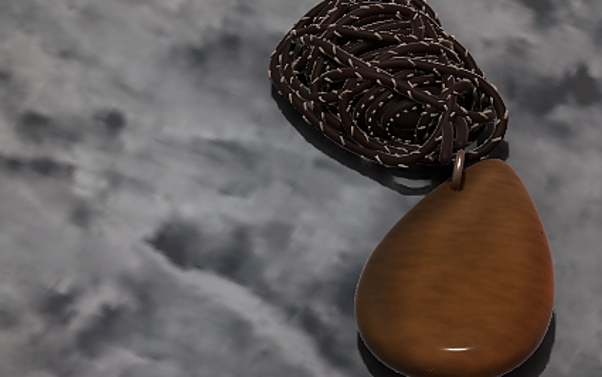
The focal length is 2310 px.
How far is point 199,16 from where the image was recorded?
1.144 ft

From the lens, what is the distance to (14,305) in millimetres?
314

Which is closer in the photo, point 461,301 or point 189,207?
point 461,301

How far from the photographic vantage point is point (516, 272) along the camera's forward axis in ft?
0.986

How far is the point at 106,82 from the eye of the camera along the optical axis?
0.341 m

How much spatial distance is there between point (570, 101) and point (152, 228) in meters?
0.064

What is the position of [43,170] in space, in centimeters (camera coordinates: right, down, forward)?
(-3.7, -0.3, 33.0)

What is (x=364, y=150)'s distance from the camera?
324 mm

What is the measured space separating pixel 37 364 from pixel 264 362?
0.099 feet

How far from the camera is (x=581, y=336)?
0.306 metres

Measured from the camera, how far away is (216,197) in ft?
1.068

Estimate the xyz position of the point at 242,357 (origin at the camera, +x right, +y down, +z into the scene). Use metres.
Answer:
(-0.008, 0.022, 0.305)

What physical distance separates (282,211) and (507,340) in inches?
1.76

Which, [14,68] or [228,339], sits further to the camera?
[14,68]

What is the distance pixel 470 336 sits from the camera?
0.962 feet

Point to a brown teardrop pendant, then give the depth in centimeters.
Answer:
(419, 321), 29.6 centimeters

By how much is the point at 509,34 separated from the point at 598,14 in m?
0.014

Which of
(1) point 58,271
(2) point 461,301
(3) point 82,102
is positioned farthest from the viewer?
(3) point 82,102
